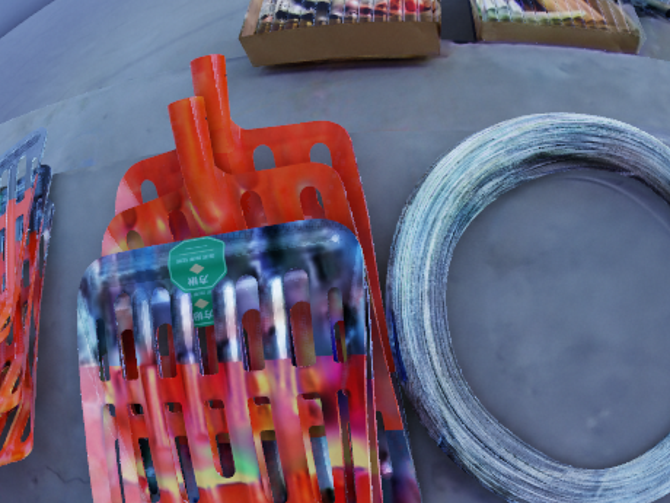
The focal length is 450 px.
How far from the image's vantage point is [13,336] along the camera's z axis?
532mm

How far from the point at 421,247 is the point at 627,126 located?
277 mm

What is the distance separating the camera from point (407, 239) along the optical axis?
0.41 metres

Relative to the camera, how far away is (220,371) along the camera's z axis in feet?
1.35

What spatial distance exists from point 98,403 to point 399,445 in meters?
0.33

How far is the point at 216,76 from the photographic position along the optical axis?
0.43 m

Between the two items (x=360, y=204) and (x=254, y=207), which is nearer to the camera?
(x=360, y=204)

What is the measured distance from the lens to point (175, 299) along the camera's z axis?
1.401 ft

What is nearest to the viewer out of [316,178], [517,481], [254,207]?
[517,481]

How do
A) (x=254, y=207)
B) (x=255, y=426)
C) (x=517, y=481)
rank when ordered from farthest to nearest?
(x=254, y=207)
(x=255, y=426)
(x=517, y=481)

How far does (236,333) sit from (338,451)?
0.15 m

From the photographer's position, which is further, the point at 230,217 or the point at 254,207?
the point at 254,207

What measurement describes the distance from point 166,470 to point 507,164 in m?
0.48

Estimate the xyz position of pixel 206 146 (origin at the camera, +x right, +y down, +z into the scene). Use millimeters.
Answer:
(-129, -104, 423)

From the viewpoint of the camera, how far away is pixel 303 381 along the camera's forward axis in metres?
0.40

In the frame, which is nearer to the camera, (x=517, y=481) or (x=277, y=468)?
(x=517, y=481)

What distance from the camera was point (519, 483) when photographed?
0.33 metres

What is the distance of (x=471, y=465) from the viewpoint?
354 millimetres

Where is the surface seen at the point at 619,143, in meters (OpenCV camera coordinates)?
(0.310, -0.129, 0.413)

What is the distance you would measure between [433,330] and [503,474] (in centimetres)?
14.7

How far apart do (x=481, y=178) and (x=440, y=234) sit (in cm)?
7.8

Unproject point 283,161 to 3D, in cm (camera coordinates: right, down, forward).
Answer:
(-5.6, -9.7, 47.1)

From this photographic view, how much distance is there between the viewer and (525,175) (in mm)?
448
